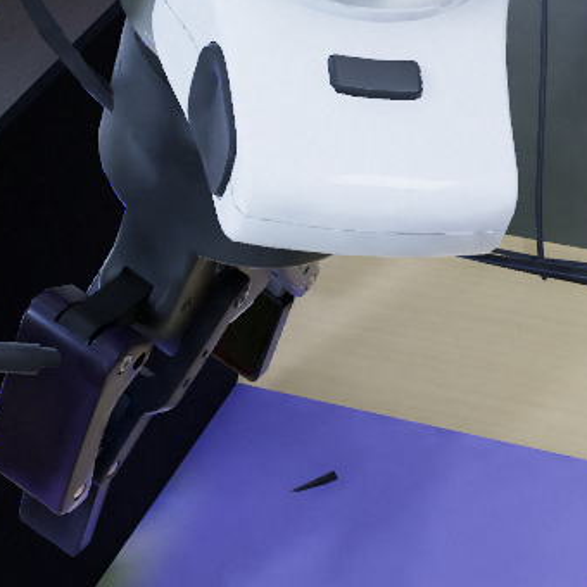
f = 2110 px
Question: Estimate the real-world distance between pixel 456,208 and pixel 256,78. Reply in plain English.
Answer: Straight line: 5.0 centimetres.

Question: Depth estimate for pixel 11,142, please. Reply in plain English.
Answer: The depth is 89.5 centimetres.

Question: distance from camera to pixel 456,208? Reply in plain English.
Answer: Around 44.9 centimetres.

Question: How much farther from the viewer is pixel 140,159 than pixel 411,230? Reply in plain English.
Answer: 6.7 centimetres behind.

